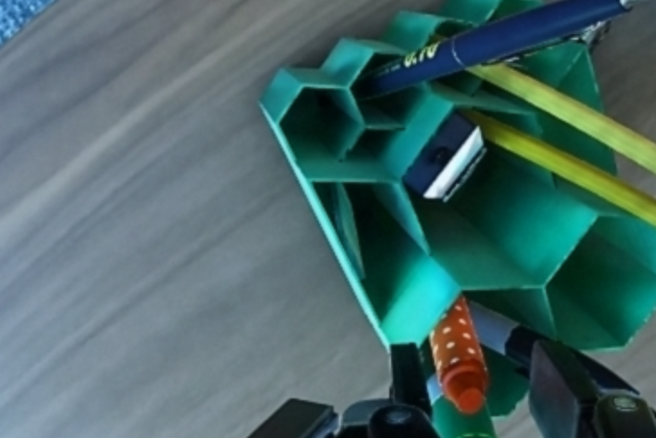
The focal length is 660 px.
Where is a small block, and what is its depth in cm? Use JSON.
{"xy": [446, 177], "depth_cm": 19.1}
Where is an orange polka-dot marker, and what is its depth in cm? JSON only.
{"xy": [455, 348], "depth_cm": 18.5}
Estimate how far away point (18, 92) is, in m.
0.21
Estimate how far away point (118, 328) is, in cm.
26.5
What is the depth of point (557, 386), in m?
0.15
